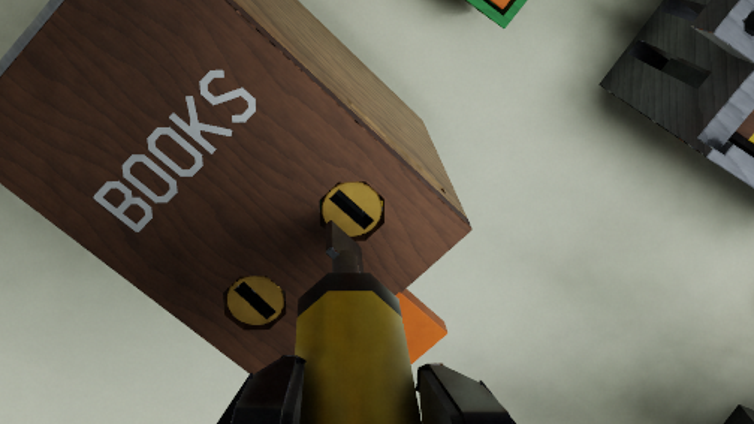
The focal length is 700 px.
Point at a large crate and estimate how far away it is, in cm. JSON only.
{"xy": [148, 146], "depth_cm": 17.5}
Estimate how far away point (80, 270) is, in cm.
29.6
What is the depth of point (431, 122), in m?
0.28
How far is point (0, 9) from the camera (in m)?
0.26
